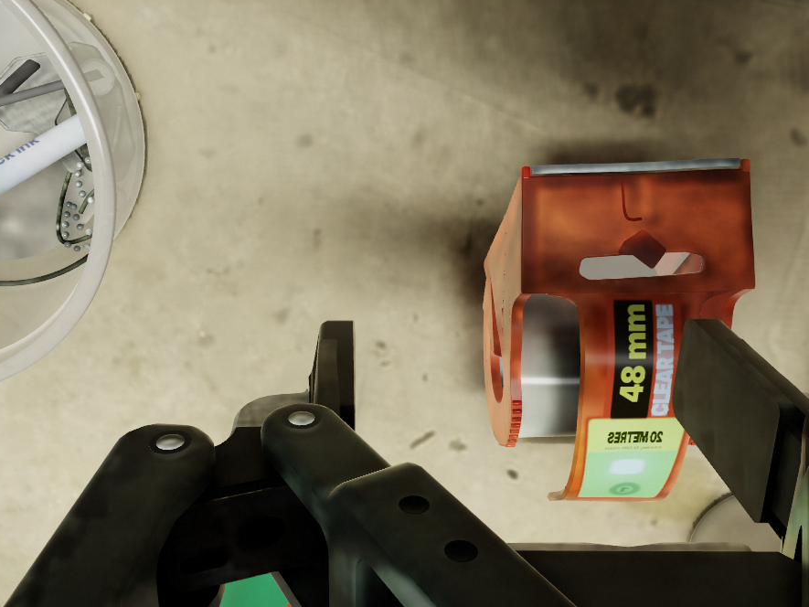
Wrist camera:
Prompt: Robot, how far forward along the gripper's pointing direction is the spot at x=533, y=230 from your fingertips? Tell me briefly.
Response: 4.0 centimeters or so.

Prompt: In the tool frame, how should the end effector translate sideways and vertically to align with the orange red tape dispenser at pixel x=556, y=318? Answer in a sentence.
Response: The gripper should go 2.6 centimeters to the right and 1.8 centimeters down.

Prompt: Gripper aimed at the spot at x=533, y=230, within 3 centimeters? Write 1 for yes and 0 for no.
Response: 1

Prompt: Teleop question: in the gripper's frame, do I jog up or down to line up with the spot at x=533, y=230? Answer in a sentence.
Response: In the gripper frame, pointing straight at the spot at x=533, y=230 requires the gripper to move up.

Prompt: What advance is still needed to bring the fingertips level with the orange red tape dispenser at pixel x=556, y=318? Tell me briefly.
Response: Around 5.7 centimeters forward.

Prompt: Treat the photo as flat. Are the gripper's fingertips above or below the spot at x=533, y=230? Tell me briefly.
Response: The gripper's fingertips appear below the spot at x=533, y=230 in the photo.

